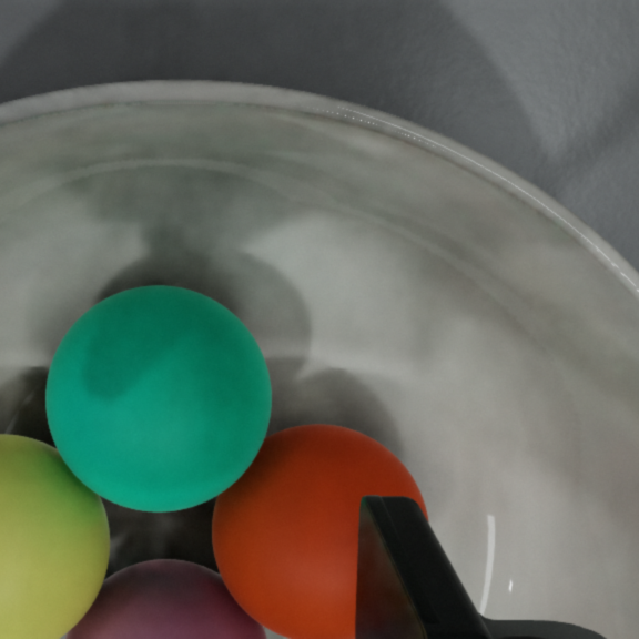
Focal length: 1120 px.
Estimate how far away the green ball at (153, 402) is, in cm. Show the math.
Real size ≈ 3.8 cm
Endpoints: (78, 478), (238, 318)
Apparent size = √((238 − 78)² + (478 − 318)²) = 226 px
Distance from the camera = focal length × real size ÷ apparent size = 1120 × 3.8 ÷ 226 = 18.8 cm
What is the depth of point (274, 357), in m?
0.220
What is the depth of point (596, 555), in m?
0.201
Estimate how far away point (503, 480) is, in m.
0.213
